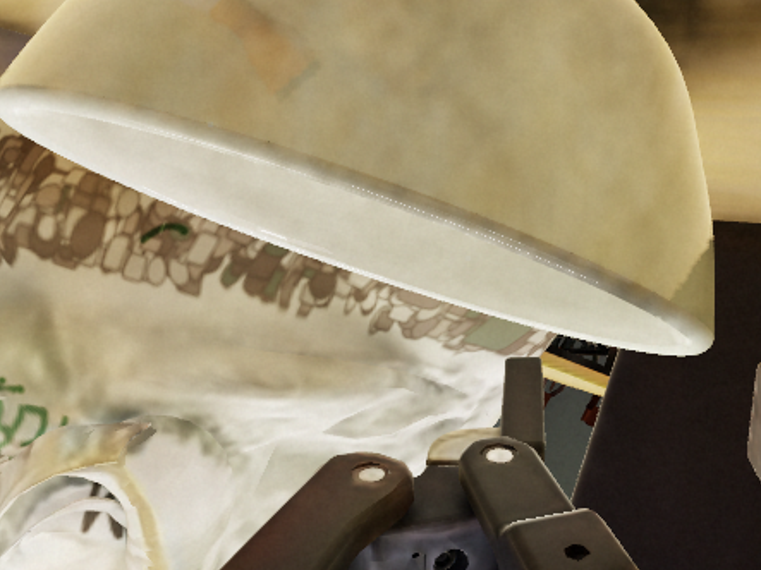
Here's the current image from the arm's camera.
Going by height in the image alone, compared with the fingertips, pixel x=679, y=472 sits lower.
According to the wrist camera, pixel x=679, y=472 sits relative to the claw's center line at 6.8 centimetres down.
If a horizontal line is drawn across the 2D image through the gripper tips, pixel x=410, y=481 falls below it.
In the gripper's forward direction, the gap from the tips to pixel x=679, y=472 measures 8.3 centimetres.
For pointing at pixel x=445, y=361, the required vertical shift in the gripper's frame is down.
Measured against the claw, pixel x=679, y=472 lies right.
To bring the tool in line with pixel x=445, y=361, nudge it left.
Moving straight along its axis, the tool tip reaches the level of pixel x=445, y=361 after 17.7 centimetres.
